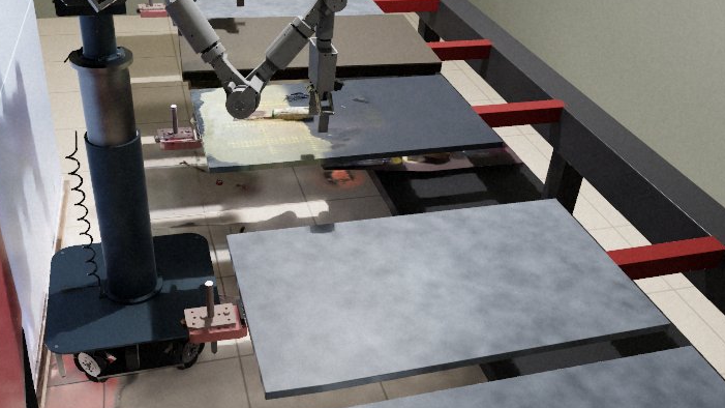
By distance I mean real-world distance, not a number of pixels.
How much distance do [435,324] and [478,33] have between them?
1615 mm

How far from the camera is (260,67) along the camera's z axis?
5.198 ft

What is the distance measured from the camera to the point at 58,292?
7.580 feet

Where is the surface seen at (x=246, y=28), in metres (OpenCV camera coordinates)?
(-0.387, -0.585, 2.413)

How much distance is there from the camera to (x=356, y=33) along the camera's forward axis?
244.0 centimetres

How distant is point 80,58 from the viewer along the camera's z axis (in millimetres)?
1877

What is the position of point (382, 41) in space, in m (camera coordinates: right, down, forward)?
(0.065, -0.534, 2.393)

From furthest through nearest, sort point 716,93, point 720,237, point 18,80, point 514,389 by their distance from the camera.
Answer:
point 716,93
point 18,80
point 720,237
point 514,389

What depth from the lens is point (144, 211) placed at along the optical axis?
2.17m

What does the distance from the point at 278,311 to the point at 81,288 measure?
1.24 metres

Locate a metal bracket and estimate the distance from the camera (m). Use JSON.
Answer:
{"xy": [174, 141], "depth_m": 1.875}

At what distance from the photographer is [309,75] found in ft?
5.59

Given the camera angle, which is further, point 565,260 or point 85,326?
point 85,326

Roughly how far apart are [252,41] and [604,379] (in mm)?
1549

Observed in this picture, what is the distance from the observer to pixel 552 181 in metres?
2.33

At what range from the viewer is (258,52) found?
224.9 centimetres

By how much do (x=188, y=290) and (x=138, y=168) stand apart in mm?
487

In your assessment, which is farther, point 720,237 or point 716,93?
point 716,93
